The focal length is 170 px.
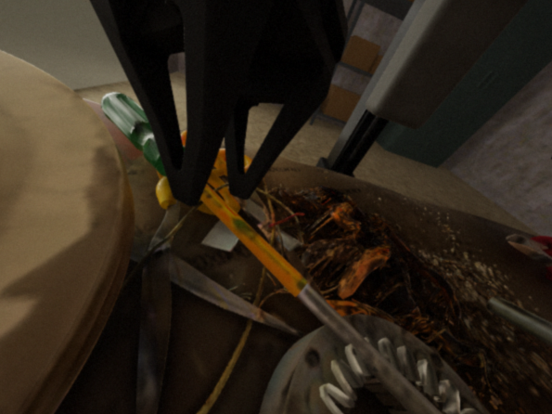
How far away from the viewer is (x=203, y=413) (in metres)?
0.064

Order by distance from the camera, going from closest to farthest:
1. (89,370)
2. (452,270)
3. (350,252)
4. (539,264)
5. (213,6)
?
(213,6) < (89,370) < (350,252) < (452,270) < (539,264)

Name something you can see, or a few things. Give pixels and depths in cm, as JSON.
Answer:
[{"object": "red-handled cutting pliers", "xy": [533, 249], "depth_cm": 21.7}, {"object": "open yellow handled scissors", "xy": [159, 296], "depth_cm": 8.2}]

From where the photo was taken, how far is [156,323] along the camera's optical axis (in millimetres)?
76

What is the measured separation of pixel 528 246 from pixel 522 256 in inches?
1.92

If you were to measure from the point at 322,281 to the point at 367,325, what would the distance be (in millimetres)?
45

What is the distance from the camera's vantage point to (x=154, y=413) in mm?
61

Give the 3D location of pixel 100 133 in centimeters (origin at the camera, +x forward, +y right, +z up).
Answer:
(6.8, -7.2, 3.0)

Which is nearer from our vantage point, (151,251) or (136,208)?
(151,251)

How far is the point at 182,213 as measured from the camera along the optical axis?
0.133m

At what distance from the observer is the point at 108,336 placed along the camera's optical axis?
0.239 ft

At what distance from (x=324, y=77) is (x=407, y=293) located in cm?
15.0

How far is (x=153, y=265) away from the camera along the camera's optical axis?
0.089 metres

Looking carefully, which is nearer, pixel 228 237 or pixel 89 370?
pixel 89 370

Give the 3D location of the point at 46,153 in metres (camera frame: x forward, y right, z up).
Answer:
(0.057, -0.080, 0.018)

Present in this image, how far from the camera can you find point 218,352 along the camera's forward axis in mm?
82

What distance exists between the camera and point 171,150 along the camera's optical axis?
0.071 m

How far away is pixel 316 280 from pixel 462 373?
0.102m
